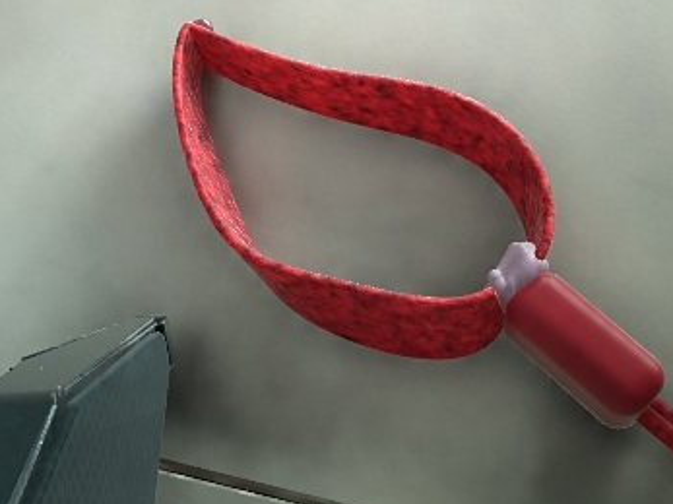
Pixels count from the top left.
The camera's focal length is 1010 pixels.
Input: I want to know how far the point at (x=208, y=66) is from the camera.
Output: 12.8 cm.
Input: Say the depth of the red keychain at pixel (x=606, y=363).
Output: 9.9 cm.
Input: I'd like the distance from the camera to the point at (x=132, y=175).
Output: 12.3 cm.
